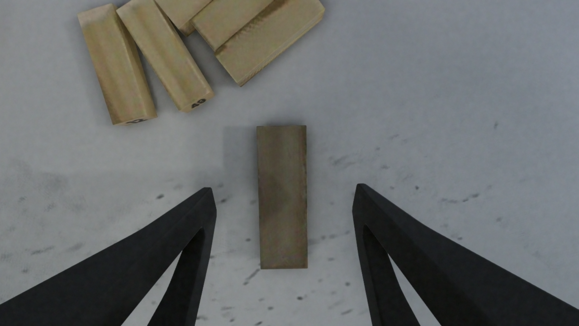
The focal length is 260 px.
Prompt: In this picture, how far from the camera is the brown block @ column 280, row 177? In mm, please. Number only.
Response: 116

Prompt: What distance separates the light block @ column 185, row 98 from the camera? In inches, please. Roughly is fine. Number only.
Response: 5

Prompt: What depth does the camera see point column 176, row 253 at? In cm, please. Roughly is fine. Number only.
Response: 7

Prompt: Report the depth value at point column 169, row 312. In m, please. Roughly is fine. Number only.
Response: 0.08

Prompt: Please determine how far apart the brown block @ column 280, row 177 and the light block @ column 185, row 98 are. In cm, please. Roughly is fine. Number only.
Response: 6

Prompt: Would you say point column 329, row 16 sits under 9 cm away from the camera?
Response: no

